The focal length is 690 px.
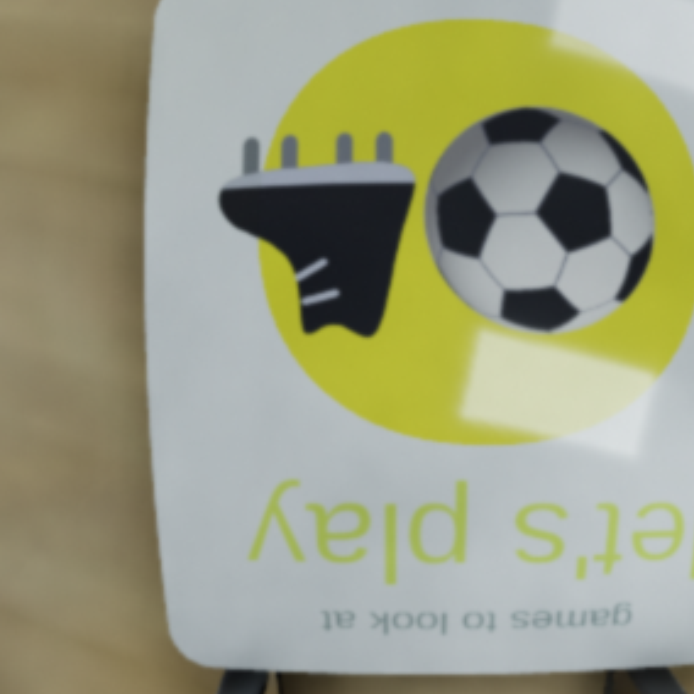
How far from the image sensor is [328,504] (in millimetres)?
88

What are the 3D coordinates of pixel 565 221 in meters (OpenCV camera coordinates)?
(0.027, -0.017, 0.084)

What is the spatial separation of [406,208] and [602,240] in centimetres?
2.5

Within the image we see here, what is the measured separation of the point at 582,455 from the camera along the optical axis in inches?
3.34

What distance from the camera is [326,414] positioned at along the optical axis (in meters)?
0.09

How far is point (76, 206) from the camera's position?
103 millimetres

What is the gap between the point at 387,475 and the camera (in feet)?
0.29

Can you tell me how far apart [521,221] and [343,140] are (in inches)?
0.98

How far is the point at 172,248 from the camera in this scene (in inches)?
3.49

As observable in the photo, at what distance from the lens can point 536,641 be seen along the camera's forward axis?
3.40 inches

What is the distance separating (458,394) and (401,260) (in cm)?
1.8

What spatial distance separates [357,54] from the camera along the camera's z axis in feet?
0.28

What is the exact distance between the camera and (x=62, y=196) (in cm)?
10.3

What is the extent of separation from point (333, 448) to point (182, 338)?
0.97 inches

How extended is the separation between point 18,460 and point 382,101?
0.08 metres

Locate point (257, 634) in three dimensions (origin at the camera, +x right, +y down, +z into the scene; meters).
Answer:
(-0.013, 0.040, 0.090)

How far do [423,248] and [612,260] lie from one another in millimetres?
24

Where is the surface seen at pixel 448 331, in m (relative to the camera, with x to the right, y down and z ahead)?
(0.013, -0.002, 0.086)
